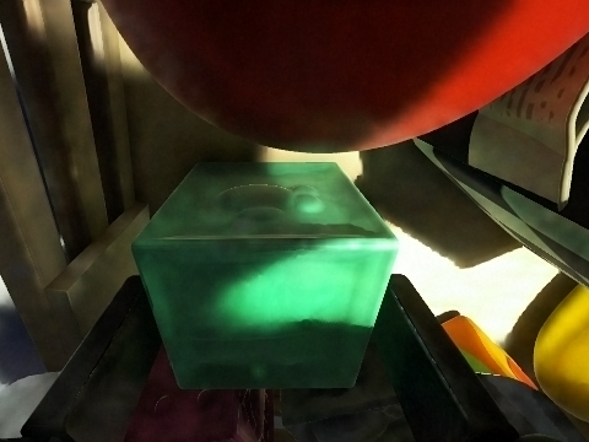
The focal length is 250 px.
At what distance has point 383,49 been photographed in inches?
0.87

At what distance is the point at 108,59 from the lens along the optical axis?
66mm

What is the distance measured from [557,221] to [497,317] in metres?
0.134

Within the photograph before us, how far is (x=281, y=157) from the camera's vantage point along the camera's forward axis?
9.4 cm

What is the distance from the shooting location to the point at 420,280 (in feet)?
0.438

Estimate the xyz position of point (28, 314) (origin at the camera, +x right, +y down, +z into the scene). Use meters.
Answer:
(-0.069, 0.024, 0.056)

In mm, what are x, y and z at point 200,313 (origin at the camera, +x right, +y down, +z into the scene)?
(-23, 23, 58)

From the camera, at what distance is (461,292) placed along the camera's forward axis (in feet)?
0.462

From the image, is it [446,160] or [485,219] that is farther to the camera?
[485,219]

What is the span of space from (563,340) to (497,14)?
178mm

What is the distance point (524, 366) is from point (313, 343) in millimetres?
194

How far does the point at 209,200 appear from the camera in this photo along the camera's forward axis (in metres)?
0.068

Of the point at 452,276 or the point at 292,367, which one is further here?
the point at 452,276

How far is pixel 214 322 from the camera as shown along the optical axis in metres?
0.060

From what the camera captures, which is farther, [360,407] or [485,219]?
[485,219]

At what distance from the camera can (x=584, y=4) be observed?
2.5 cm

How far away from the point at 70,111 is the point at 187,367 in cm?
7.3

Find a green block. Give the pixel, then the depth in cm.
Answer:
(269,235), 5.4 cm
